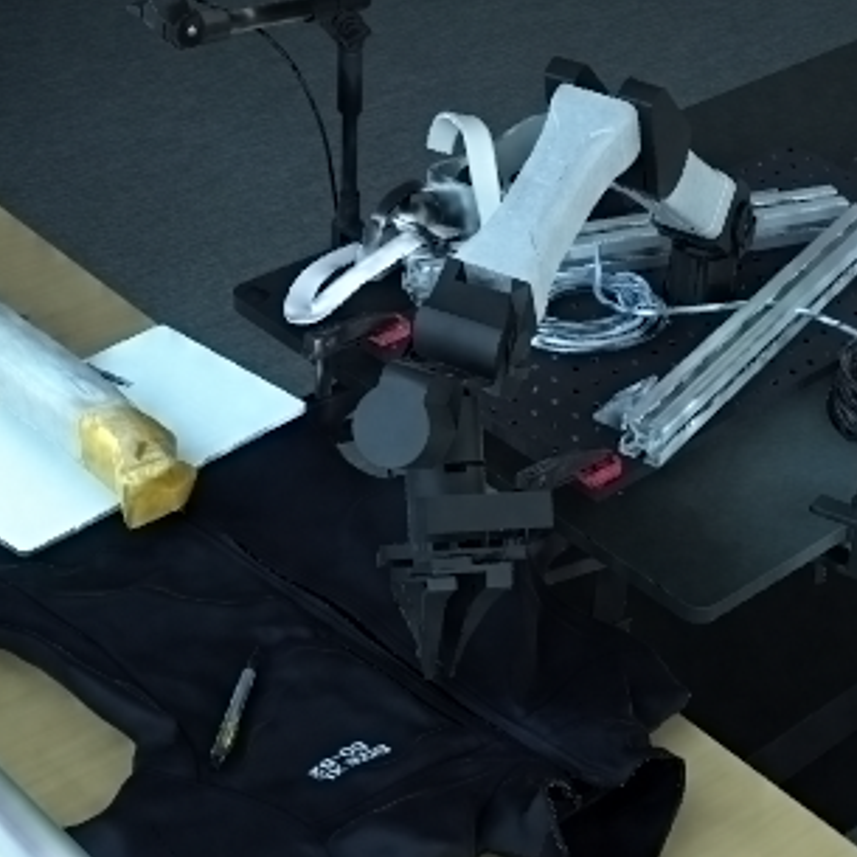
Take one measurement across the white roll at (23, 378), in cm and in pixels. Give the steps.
Actual size ≈ 6.9 cm
Opposite edges: (1, 404), (56, 342)
Apparent size = √((56 − 1)² + (404 − 342)²) = 83 px
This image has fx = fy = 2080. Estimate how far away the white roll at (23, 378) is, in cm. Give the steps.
Distance = focal length × actual size ÷ apparent size = 2080 × 6.9 ÷ 83 = 172.9 cm
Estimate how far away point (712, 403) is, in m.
1.796
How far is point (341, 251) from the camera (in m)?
1.980
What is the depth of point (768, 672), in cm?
243.3
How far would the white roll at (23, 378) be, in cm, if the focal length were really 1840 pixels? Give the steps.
Distance = focal length × actual size ÷ apparent size = 1840 × 6.9 ÷ 83 = 153.0 cm
